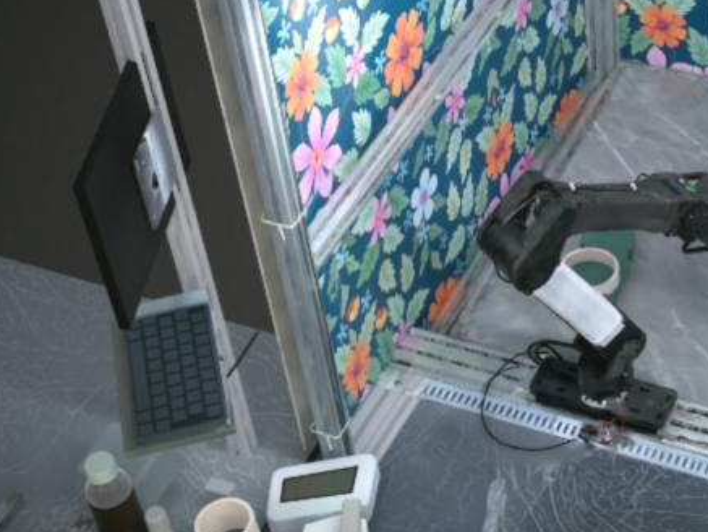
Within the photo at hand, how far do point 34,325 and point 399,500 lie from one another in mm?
700

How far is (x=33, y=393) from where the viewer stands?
2513 mm

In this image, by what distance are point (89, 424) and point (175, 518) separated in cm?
23.6

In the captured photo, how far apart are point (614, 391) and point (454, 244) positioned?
420 millimetres

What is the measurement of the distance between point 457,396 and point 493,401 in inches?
2.07

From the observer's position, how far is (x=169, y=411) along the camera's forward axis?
1.94 m

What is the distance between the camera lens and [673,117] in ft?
9.14

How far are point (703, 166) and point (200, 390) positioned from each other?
1.09m

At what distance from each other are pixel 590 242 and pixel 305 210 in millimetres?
683

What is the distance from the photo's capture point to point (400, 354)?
2472mm

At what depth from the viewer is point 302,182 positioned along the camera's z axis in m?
2.09

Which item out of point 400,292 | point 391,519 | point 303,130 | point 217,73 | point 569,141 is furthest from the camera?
point 569,141

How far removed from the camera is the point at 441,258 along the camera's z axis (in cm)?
256.9

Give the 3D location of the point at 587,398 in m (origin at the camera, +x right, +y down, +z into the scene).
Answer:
(0.324, 0.183, 2.317)

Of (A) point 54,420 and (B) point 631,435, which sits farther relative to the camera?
(A) point 54,420

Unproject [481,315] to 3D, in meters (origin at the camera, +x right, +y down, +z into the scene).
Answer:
(0.192, 0.074, 2.512)

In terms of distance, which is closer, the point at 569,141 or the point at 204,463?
the point at 204,463

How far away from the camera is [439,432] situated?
234.5cm

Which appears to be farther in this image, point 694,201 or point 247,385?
point 247,385

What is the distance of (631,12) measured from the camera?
2.88 m

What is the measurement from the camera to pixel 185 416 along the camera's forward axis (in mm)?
1933

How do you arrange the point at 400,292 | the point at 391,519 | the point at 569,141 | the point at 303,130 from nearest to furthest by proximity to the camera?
the point at 303,130
the point at 391,519
the point at 400,292
the point at 569,141

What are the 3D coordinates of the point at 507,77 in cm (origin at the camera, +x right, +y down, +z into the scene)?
(24.4, -29.9, 264.4)
